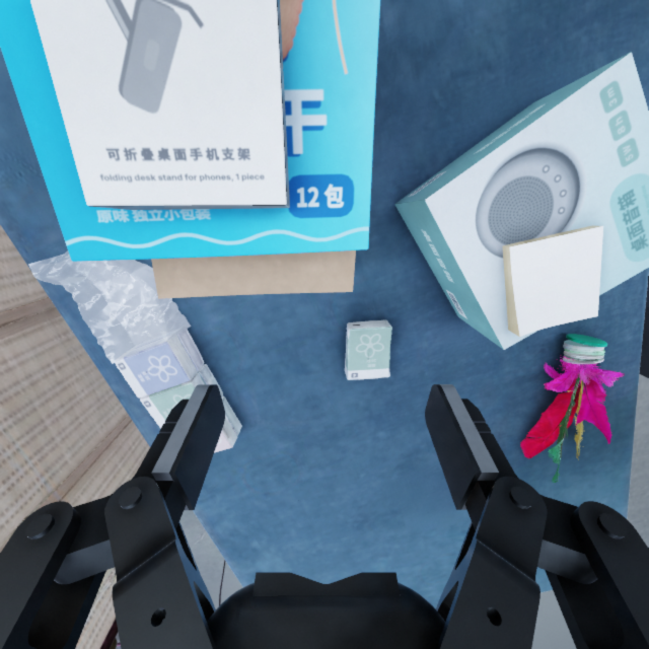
Query: Between the feathered shuttlecock at (574, 354) and pixel (611, 136), which is nearer the lens?
Result: pixel (611, 136)
Query: Looking at this photo, what's the depth of pixel (159, 470), in cm? Number only.
Result: 8.2
Query: Work out which of pixel (352, 588) and pixel (534, 446) is closer to the camera.
Result: pixel (352, 588)
Query: Need depth of pixel (517, 137) from the camera. (Unit: cm) Number only.
Result: 21.2
Query: Give me the depth of pixel (41, 97). (Unit: cm) Number only.
Result: 10.6
Query: Give me the range from the camera to pixel (303, 104). (Unit: cm) Number only.
Result: 11.3
